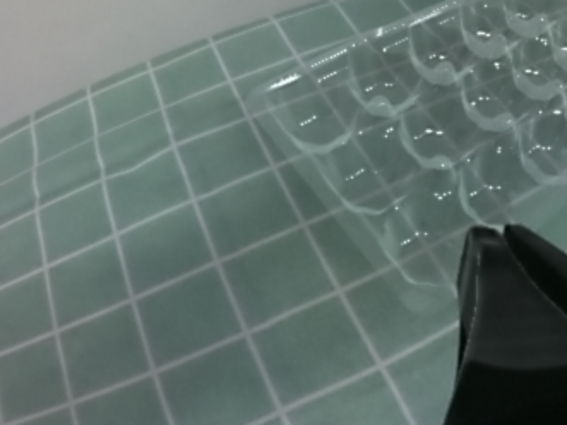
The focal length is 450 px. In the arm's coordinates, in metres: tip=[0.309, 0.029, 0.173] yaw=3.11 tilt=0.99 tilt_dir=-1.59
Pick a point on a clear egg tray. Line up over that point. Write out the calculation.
Clear egg tray: at (408, 151)
Where the gripper would land: (433, 335)
Offset right in the image ≈ -0.010 m
Offset up in the image ≈ 0.085 m
Image right, in the arm's axes = (cos(yaw), sin(yaw)) = (cos(3.11), sin(3.11)) = (-1.000, 0.032)
Image up, in the arm's axes = (-sin(yaw), cos(yaw)) = (-0.032, -1.000)
Move = offset right × image right + offset up × image up = -0.010 × (-1.000, 0.032) + 0.085 × (-0.032, -1.000) = (0.007, -0.085) m
New position = tip + move = (0.309, 0.029) + (0.007, -0.085) = (0.316, -0.056) m
Distance to move = √(0.007² + (-0.085)²) = 0.085 m
Lined up before the move (within 0.02 m)? 0.085 ≥ 0.02, so no
